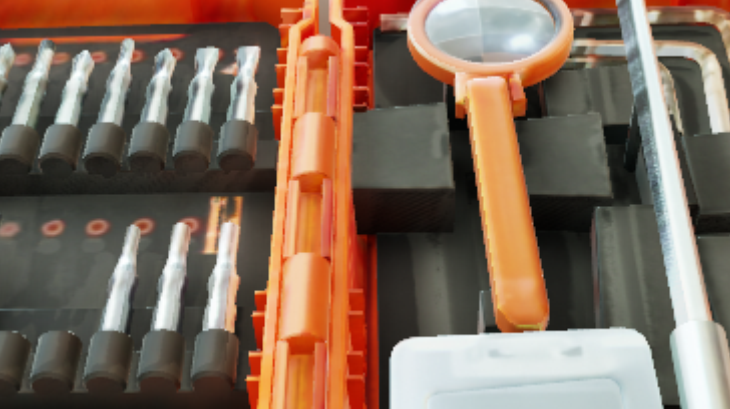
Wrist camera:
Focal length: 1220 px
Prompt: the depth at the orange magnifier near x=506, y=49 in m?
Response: 0.201m

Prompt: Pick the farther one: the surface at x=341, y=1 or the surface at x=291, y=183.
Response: The surface at x=341, y=1

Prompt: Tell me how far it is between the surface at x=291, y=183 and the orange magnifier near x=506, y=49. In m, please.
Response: 0.048m

